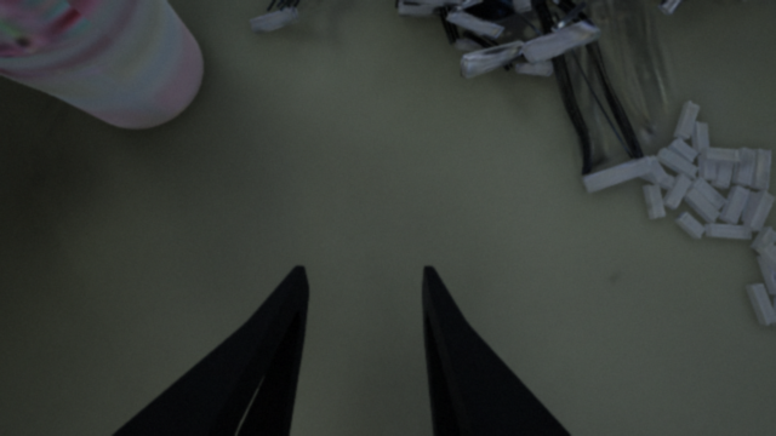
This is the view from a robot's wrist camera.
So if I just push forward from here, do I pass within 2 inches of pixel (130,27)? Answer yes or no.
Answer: no
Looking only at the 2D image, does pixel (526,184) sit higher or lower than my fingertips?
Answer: higher
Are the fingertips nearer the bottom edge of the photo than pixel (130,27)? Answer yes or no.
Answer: yes
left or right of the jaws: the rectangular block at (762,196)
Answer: right
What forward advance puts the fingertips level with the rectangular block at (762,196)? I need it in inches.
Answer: 3.7 inches
